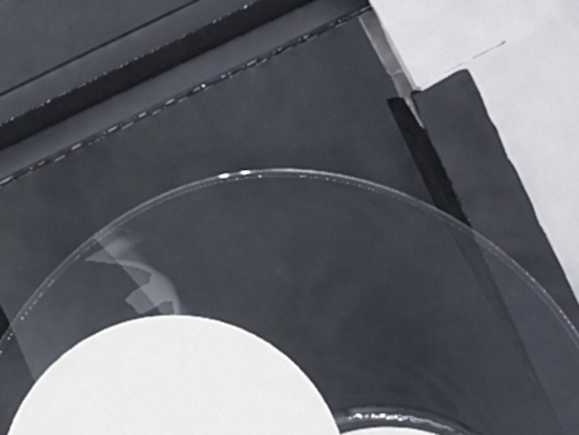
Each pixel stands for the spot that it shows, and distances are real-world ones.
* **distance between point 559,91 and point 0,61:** 218mm.
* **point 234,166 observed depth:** 506mm.
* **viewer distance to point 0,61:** 519mm.
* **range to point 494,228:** 326mm.
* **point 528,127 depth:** 322mm.
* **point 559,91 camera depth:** 321mm.
